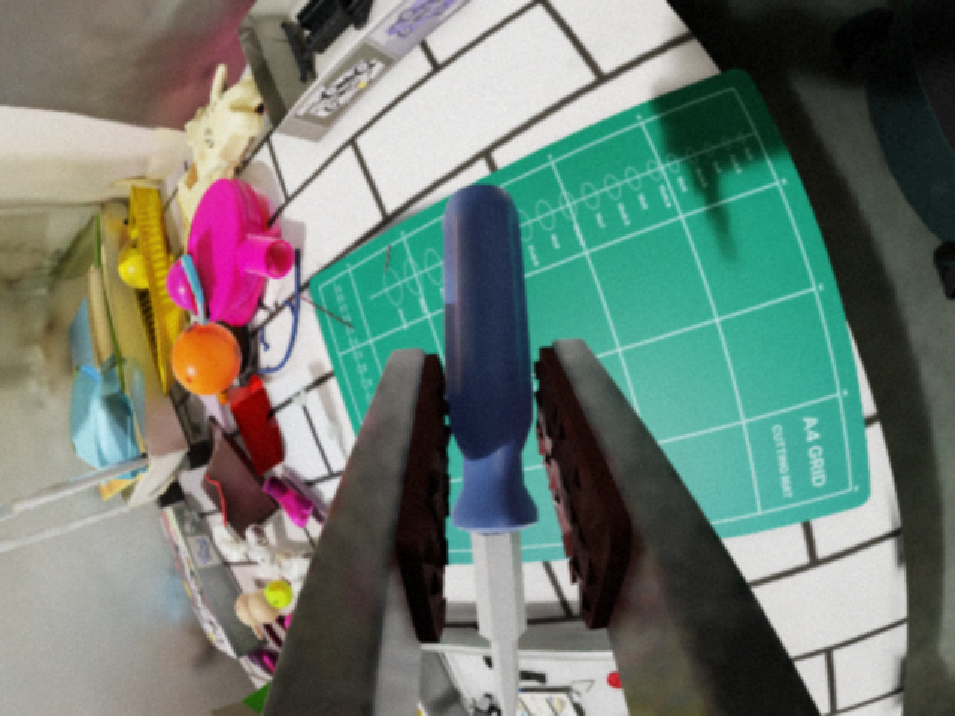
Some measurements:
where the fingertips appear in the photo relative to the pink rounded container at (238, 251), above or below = below
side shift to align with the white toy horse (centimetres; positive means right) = -19.5
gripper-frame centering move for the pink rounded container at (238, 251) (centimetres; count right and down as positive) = (-16.8, 1.3)
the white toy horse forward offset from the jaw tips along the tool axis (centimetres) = 20.3
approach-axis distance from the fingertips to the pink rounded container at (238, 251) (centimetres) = 24.2
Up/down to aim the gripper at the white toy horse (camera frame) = down
